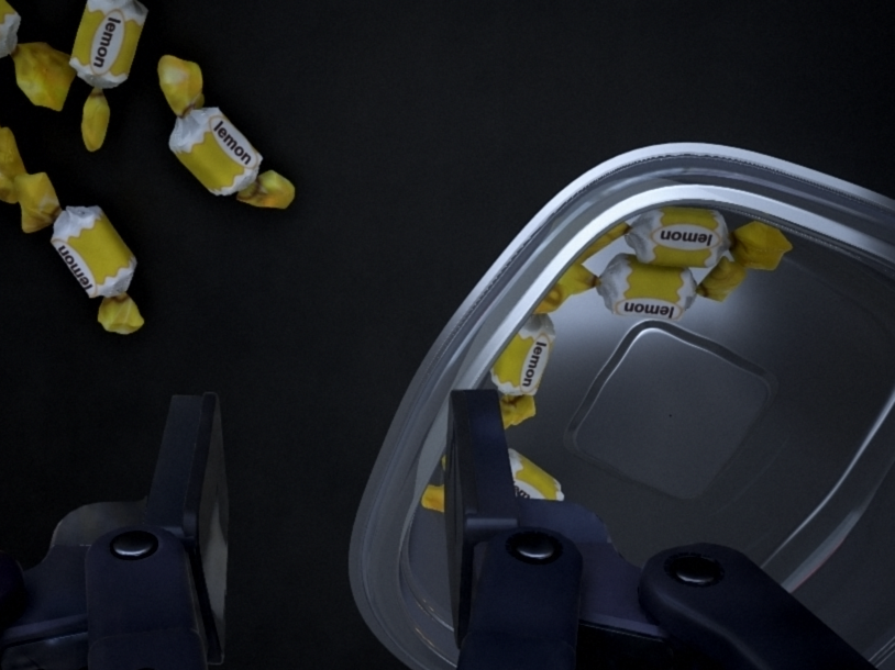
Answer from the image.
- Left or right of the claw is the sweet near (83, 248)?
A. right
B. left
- B. left
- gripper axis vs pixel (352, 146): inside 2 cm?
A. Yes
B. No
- A. Yes
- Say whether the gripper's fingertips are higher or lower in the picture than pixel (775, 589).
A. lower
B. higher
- B. higher
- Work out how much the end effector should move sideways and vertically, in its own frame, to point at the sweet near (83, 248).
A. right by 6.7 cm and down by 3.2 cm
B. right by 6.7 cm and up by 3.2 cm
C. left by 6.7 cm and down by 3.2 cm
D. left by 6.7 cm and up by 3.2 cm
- C. left by 6.7 cm and down by 3.2 cm
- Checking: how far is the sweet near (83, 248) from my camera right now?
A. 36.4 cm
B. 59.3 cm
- A. 36.4 cm
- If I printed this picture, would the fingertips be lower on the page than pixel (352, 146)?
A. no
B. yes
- B. yes
